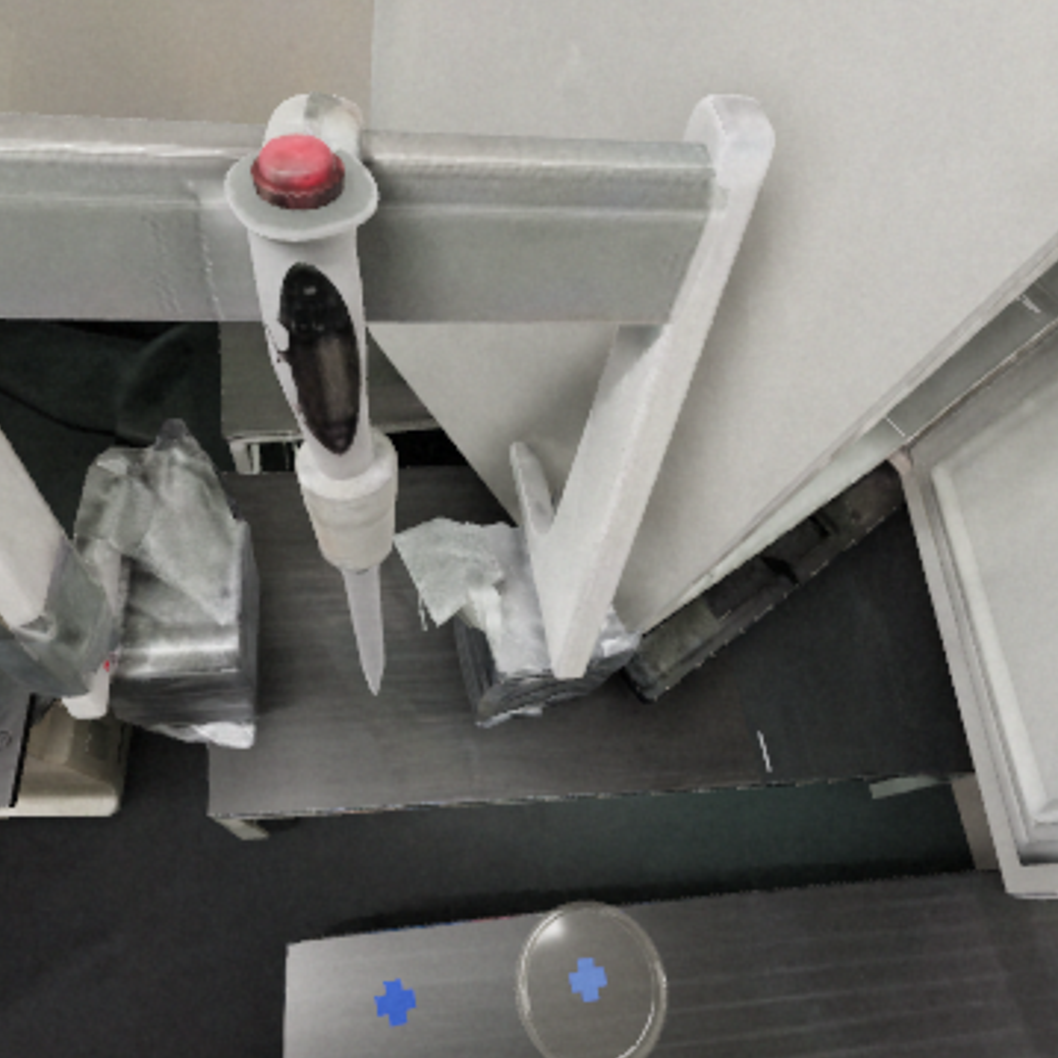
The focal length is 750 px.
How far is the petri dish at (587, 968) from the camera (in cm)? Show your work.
Physical size ≈ 9.3 cm
Edge pixels: (516, 991), (668, 991)
Size in pixels = 668 - 516 = 152 px
Distance from the camera = focal length × physical size / size in pixels = 750 × 9.3 / 152 = 45.9 cm
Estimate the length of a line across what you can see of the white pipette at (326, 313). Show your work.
Physical size ≈ 16.2 cm
Edge pixels: (282, 102), (378, 562)
Size in pixels = √((378 - 282)² + (562 - 102)²) = 470 px
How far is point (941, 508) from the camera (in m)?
0.561
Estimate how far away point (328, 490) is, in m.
0.268
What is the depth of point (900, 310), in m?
0.244
